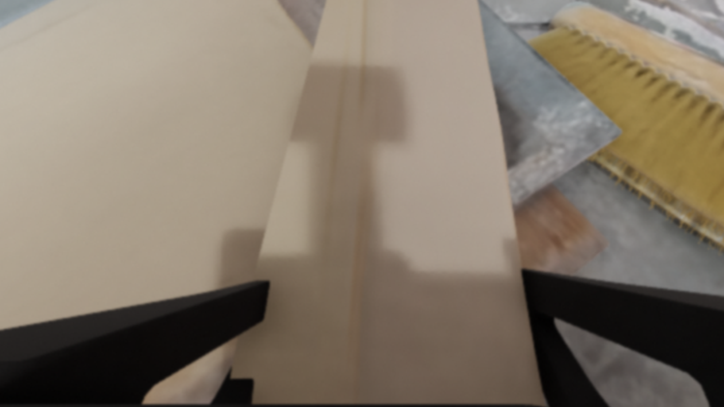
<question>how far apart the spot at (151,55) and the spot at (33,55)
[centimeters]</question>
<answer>7.5</answer>
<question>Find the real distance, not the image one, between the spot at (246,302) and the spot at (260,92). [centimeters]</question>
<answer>13.7</answer>
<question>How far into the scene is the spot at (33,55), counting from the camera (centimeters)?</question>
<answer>21.7</answer>
